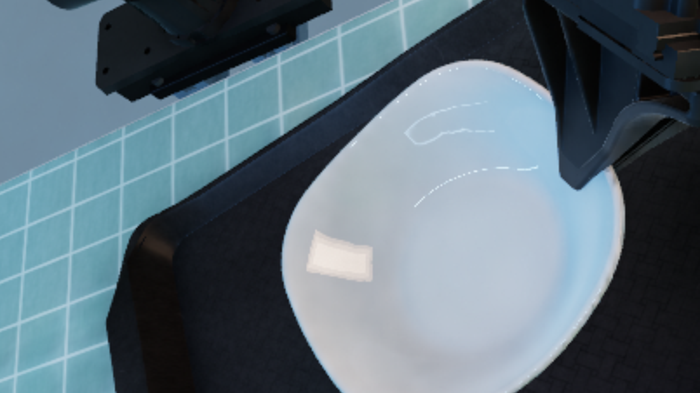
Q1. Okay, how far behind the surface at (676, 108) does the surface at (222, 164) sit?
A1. The surface at (222, 164) is farther from the camera than the surface at (676, 108) by 19.9 inches.

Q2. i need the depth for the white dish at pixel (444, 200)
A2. The distance from the camera to the white dish at pixel (444, 200) comes out to 19.2 inches.

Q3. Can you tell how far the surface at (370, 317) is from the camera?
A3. Relative to the camera, the surface at (370, 317) sits at a depth of 18.9 inches.

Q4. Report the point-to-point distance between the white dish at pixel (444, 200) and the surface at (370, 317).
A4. Between the white dish at pixel (444, 200) and the surface at (370, 317), the distance is 2.1 inches.

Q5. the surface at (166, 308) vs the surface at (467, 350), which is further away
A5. Of the surface at (166, 308) and the surface at (467, 350), the one farther from the camera is the surface at (166, 308).

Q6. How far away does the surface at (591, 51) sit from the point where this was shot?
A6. From where the picture was taken, the surface at (591, 51) is about 15.7 inches away.

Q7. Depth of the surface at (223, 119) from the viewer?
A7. The photo places the surface at (223, 119) at a depth of 33.8 inches.

